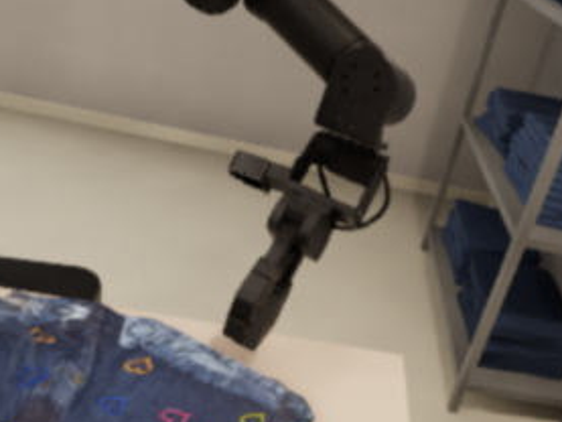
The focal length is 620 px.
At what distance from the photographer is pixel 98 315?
751mm

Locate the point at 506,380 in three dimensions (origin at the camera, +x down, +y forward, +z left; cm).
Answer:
(51.0, 174.0, -67.9)

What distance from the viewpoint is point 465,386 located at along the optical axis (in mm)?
1707

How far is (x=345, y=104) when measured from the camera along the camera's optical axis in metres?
0.68

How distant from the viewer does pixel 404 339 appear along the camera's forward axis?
6.710ft

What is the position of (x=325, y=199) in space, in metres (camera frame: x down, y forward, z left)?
(-0.011, 0.724, -0.056)

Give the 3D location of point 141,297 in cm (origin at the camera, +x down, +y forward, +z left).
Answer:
(28.5, 206.2, 43.5)

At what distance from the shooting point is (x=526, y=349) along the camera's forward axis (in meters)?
1.73

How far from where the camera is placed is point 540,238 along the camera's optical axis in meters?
1.48

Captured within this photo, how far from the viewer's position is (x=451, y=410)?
1754 mm

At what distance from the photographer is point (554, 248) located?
58.23 inches

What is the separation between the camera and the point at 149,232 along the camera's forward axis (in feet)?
7.95
